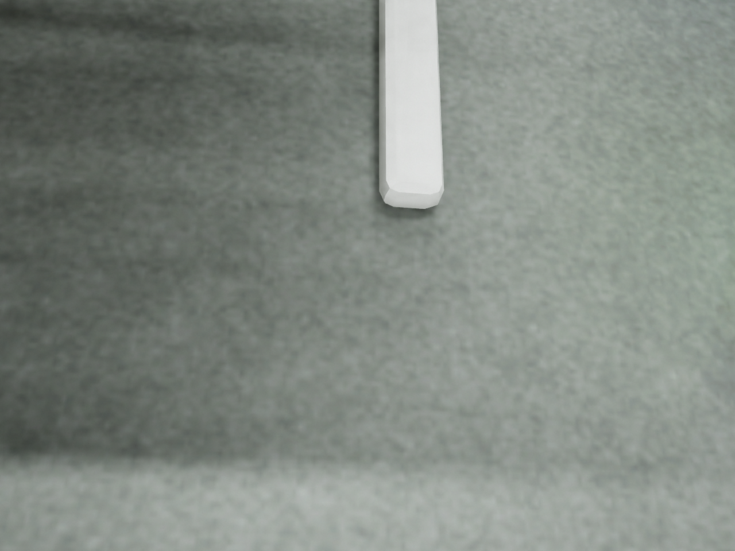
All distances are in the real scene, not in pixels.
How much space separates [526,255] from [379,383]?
19.4cm

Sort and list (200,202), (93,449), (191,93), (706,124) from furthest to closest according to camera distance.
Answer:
(706,124) > (191,93) > (200,202) > (93,449)

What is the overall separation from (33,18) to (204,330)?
376 mm

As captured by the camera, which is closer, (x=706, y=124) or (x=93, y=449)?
(x=93, y=449)

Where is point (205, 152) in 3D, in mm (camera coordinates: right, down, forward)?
(-154, -116, 758)

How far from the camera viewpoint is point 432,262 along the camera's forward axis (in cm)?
74.3

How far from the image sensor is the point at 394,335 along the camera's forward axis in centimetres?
70.7

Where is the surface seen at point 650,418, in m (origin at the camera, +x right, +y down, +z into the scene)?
(0.250, 0.127, 0.707)

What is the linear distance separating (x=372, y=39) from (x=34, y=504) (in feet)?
1.80

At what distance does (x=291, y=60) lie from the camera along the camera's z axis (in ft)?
2.68

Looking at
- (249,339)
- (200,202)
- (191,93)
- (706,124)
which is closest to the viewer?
(249,339)

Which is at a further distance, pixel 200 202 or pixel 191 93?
pixel 191 93

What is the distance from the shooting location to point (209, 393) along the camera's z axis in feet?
2.18

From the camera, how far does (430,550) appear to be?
0.64 m

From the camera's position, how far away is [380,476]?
65.5 cm

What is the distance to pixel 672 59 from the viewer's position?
34.95 inches

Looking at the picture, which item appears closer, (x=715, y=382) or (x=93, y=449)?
(x=93, y=449)

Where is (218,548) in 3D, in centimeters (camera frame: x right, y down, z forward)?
(-11.5, 21.0, 61.5)

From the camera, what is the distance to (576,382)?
2.337 feet

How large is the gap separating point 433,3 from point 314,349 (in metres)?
0.39

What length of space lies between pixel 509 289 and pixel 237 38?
1.235 feet

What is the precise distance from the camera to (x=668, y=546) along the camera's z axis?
663mm

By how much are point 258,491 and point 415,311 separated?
20.8cm
